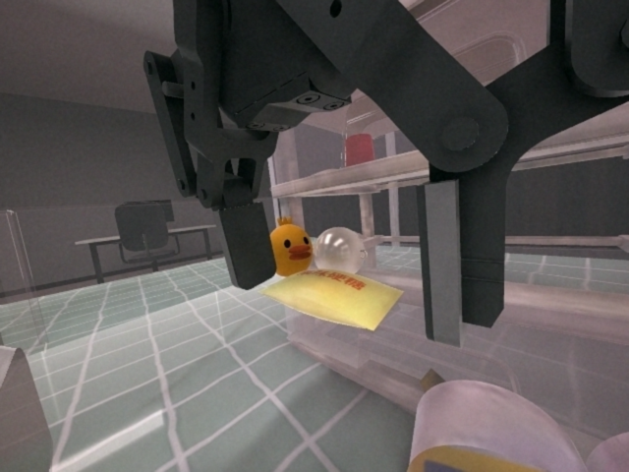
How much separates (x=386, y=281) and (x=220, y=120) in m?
0.12

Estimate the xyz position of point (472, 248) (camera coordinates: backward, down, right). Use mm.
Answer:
(-45, 2, 31)

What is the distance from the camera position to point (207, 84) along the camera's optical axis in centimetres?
6.8

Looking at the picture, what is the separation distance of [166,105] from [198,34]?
4.6 cm

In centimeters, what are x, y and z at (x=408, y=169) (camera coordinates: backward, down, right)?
(-10.0, -2.9, 4.1)

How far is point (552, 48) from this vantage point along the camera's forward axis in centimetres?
3.2

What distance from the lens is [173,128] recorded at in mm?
97

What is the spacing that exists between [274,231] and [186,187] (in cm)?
5.5

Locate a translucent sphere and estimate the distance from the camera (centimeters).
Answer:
[328, 244], 12.0 centimeters

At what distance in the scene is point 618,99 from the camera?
0.099ft

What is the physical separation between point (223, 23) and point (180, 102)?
1.91 inches

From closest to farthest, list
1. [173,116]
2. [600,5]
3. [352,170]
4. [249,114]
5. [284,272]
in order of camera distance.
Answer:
[600,5], [249,114], [173,116], [352,170], [284,272]

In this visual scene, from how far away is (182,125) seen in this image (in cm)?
9.9

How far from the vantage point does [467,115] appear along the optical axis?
0.119ft

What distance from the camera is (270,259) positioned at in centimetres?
11.4

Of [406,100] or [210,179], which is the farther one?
[210,179]

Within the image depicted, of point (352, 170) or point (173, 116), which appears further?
point (352, 170)

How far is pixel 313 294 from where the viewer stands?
0.265 feet
